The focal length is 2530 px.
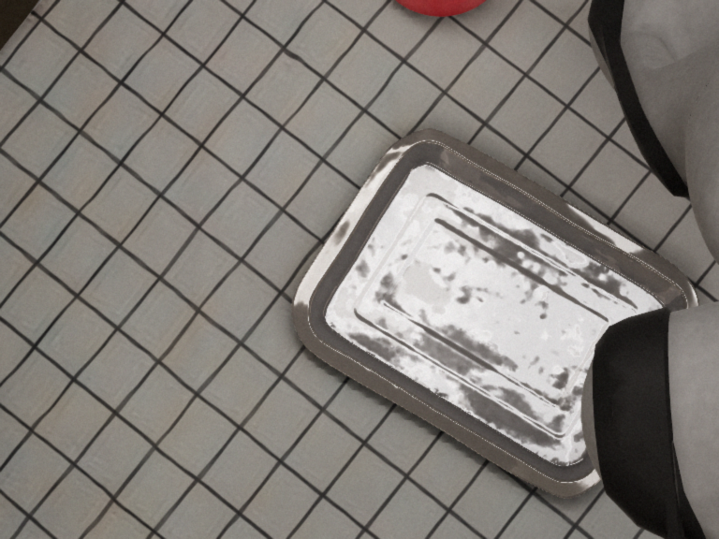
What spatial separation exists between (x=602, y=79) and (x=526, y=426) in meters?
0.263

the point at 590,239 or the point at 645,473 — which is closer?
the point at 645,473

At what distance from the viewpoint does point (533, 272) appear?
1817mm

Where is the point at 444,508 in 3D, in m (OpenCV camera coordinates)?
(0.060, 0.169, 1.786)

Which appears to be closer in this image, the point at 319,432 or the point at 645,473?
the point at 645,473

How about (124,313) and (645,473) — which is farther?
(124,313)

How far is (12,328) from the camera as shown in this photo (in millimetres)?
1823

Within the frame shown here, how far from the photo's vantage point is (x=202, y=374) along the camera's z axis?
1812mm

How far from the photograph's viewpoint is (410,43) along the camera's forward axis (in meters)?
1.859

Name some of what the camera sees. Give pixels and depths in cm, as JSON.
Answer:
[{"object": "grey tray", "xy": [412, 308], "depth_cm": 181.4}]

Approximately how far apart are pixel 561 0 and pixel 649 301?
23.5 centimetres

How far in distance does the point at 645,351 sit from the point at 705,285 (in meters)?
0.632

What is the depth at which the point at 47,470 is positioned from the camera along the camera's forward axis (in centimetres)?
180.1

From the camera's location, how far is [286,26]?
1865 millimetres

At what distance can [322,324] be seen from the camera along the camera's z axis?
1.811 metres

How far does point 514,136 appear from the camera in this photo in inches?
72.51

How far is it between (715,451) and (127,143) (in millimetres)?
774

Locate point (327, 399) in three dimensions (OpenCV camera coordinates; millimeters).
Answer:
(-23, 93, 1805)
